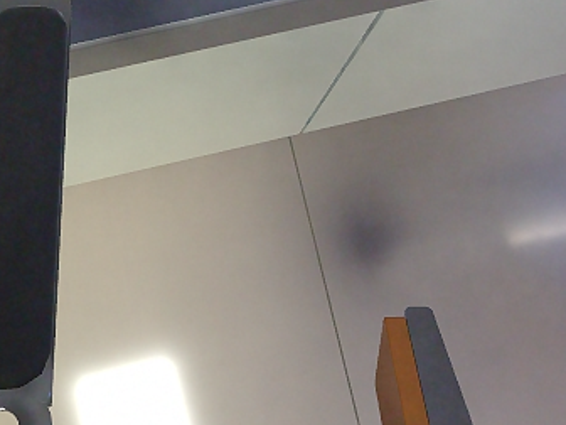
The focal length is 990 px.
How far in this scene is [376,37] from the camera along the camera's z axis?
0.627m

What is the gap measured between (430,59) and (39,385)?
2.009 ft

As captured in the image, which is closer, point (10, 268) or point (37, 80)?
point (10, 268)

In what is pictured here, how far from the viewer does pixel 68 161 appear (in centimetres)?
82.7

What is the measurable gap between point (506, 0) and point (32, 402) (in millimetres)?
493

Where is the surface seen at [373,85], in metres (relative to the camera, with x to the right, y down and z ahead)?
(0.073, -0.103, 0.814)

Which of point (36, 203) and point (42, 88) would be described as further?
point (42, 88)

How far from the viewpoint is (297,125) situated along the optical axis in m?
0.951

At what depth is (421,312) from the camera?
144 millimetres

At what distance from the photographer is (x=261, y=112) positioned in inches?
32.09

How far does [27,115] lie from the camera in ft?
0.730

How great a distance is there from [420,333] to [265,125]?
765 mm

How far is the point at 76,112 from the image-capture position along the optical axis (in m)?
0.630

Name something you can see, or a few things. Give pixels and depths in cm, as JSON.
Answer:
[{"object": "ladle", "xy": [24, 112], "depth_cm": 22.3}]

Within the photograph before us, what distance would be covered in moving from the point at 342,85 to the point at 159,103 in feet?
0.559

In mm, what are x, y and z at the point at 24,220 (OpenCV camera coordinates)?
(-54, 2, 204)

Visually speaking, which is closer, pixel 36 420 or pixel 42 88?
pixel 36 420

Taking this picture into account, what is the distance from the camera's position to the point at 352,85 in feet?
2.589
